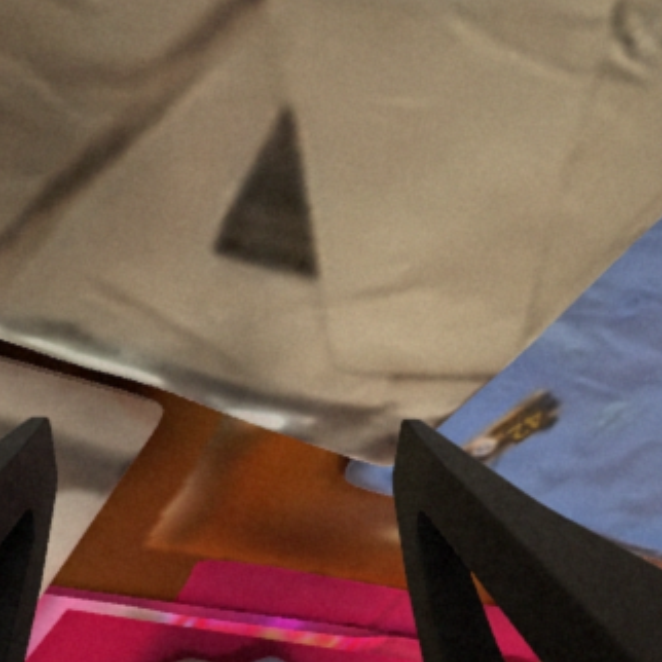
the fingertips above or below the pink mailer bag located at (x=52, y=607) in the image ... above
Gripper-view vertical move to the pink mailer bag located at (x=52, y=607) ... down
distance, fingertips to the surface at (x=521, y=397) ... 20cm
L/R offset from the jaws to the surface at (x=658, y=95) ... 10cm to the right
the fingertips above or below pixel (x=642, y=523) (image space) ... above
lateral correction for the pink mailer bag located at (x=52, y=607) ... left
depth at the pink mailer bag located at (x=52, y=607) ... 33cm
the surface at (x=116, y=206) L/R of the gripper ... left
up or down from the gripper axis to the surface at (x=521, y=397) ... down
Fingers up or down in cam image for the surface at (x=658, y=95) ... up
